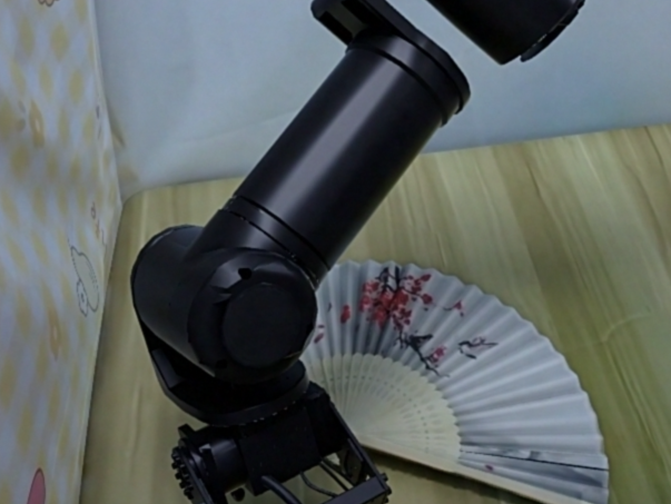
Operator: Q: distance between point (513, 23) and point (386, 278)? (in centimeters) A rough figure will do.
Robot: Straight line: 33 cm.
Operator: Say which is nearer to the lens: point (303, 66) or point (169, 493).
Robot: Point (169, 493) is the nearer one.
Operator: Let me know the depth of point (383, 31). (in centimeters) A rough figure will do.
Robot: Roughly 56 cm.
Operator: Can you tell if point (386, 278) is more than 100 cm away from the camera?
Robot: No
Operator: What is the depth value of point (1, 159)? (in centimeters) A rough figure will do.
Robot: Looks like 58 cm.
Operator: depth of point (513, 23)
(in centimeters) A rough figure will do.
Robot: Roughly 54 cm from the viewpoint.
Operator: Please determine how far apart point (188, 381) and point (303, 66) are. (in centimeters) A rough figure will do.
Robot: roughly 39 cm
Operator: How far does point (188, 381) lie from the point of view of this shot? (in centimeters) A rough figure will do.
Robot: Somewhere near 60 cm.
